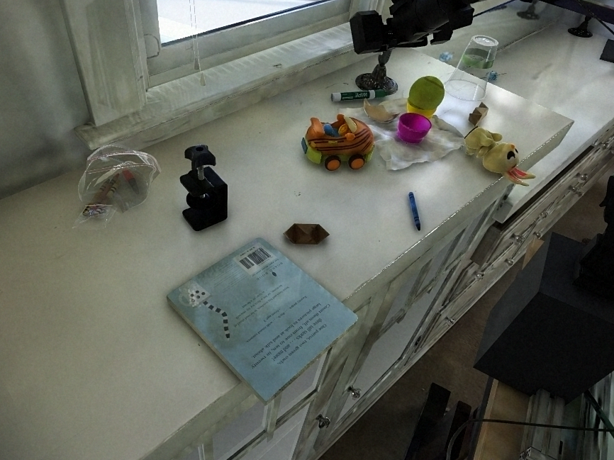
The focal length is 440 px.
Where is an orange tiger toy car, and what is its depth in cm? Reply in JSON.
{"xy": [360, 145], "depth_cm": 74.0}
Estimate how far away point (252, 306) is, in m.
0.54
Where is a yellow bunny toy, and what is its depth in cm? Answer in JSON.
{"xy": [505, 160], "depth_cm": 74.8}
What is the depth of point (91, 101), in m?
0.66
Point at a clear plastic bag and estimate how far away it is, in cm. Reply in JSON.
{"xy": [132, 178], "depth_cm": 61.5}
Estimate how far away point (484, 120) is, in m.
0.90
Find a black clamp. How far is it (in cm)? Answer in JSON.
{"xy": [213, 204], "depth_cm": 63.3}
